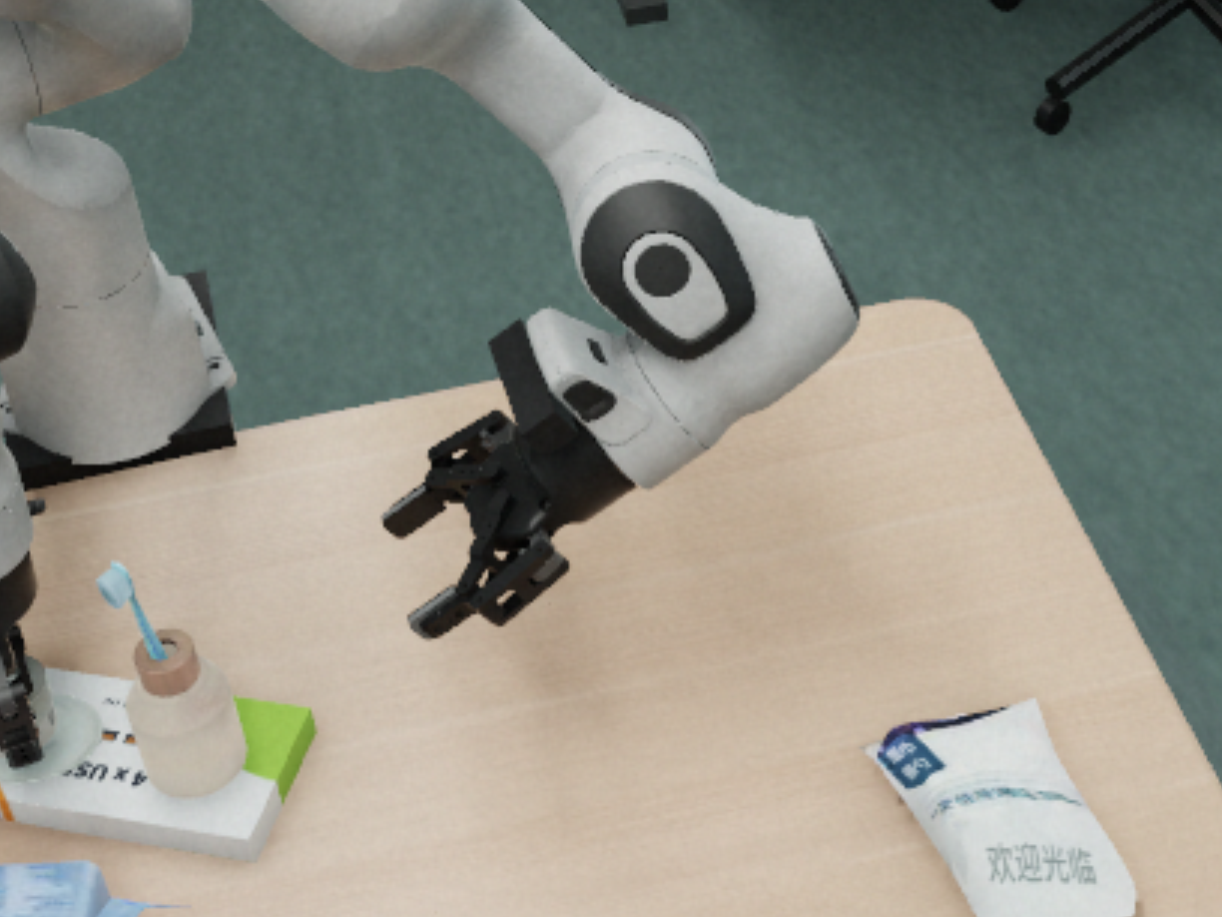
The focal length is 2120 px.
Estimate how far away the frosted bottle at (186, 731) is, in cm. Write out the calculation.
True size ≈ 6.3 cm
Endpoints: (138, 747), (236, 715)
Size in the image = √((236 − 138)² + (747 − 715)²) = 103 px
Depth = focal length × true size / size in the image = 2120 × 6.3 / 103 = 129.7 cm
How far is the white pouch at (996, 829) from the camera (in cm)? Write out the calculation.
True size ≈ 9.7 cm
Endpoints: (943, 858), (1074, 788)
Size in the image = √((1074 − 943)² + (858 − 788)²) = 149 px
Depth = focal length × true size / size in the image = 2120 × 9.7 / 149 = 138.0 cm
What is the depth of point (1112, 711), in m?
1.41
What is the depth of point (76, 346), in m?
1.56
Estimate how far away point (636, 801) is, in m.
1.37
